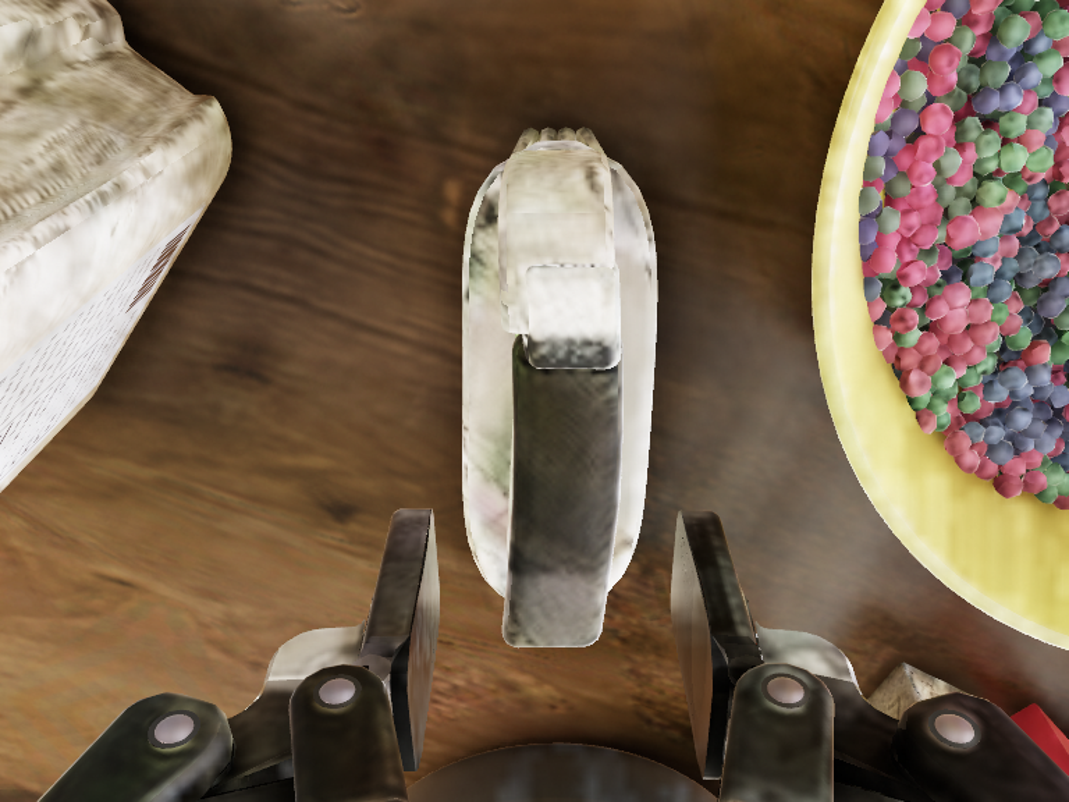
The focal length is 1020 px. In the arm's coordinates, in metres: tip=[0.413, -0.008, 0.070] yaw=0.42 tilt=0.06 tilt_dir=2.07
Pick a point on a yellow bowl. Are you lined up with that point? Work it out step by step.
Yellow bowl: pixel (1014, 533)
Going straight down, the gripper lands at: (553, 504)
Offset right in the picture ≈ 0.092 m
Offset up in the picture ≈ -0.016 m
Picture right, in the arm's axes = (cos(yaw), sin(yaw)) = (cos(0.42), sin(0.42)) = (0.913, 0.408)
Picture up, in the arm's axes = (-sin(yaw), cos(yaw)) = (-0.408, 0.913)
Move = offset right × picture right + offset up × picture up = 0.092 × (0.913, 0.408) + (-0.016) × (-0.408, 0.913) = (0.091, 0.023) m
New position = tip + move = (0.413, -0.008) + (0.091, 0.023) = (0.504, 0.015) m
Length of the move = √(0.091² + 0.023²) = 0.094 m
Lined up (within 0.02 m)? 0.094 ≥ 0.02, so no
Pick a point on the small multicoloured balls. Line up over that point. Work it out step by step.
Small multicoloured balls: pixel (975, 171)
Going straight down, the gripper lands at: (553, 504)
Offset right in the picture ≈ 0.078 m
Offset up in the picture ≈ 0.053 m
Picture right, in the arm's axes = (cos(yaw), sin(yaw)) = (cos(0.42), sin(0.42)) = (0.913, 0.408)
Picture up, in the arm's axes = (-sin(yaw), cos(yaw)) = (-0.408, 0.913)
Move = offset right × picture right + offset up × picture up = 0.078 × (0.913, 0.408) + 0.053 × (-0.408, 0.913) = (0.050, 0.080) m
New position = tip + move = (0.413, -0.008) + (0.050, 0.080) = (0.463, 0.072) m
Length of the move = √(0.050² + 0.080²) = 0.094 m
Already lined up (within 0.02 m)? 0.094 ≥ 0.02, so no
